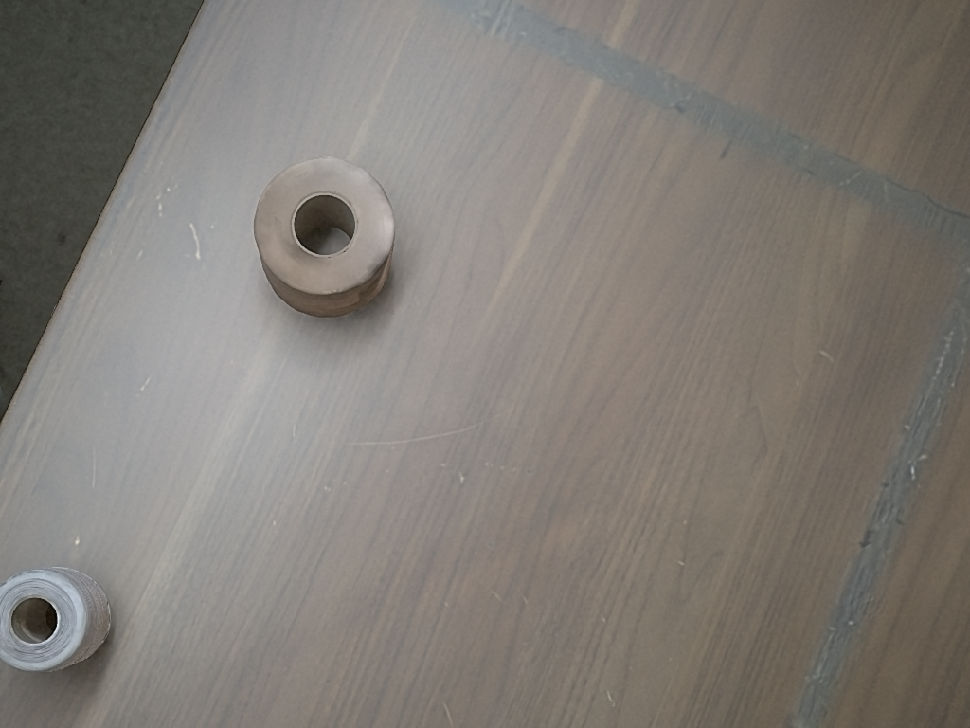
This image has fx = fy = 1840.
<question>In this picture, how far from the camera is the tan roll?</question>
<answer>0.938 m</answer>
<question>Jaw opening for the tan roll?</question>
<answer>0.071 m</answer>
<question>Need depth of the white spool from the camera.</question>
<answer>0.891 m</answer>
